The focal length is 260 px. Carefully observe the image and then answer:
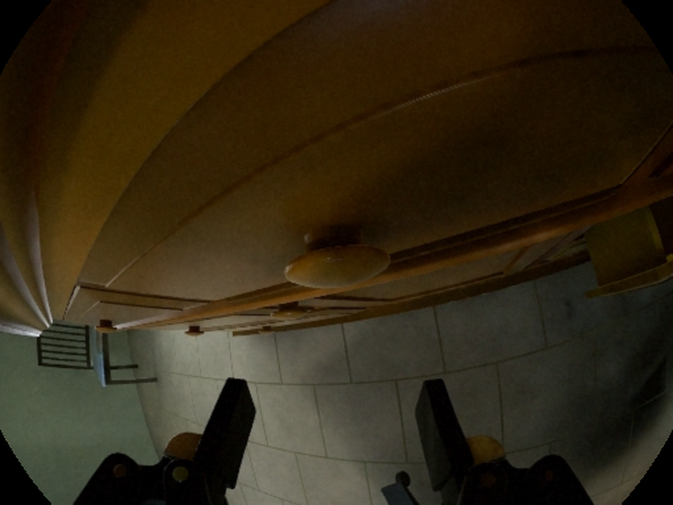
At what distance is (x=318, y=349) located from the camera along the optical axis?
85.3cm

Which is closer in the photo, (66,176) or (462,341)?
(66,176)

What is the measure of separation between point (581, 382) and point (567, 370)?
68 mm

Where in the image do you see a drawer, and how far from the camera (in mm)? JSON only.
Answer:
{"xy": [145, 305], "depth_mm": 226}

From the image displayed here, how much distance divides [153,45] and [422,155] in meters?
0.069

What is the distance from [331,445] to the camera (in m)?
0.752

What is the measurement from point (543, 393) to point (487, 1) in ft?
2.702

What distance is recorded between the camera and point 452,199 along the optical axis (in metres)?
0.095

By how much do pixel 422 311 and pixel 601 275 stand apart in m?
0.518

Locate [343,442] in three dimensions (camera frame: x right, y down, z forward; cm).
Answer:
(2.5, 65.0, 73.4)

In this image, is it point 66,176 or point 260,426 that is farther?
point 260,426

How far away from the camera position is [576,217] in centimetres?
12.8

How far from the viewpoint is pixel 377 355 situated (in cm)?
74.9

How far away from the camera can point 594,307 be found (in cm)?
45.3

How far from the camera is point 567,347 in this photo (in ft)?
1.563

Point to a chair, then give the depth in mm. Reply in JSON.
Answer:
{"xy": [103, 359], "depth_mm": 1131}

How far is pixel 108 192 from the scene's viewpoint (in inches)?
2.42

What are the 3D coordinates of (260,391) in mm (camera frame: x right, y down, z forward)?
(-311, 571, 946)

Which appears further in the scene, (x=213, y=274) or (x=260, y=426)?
(x=260, y=426)
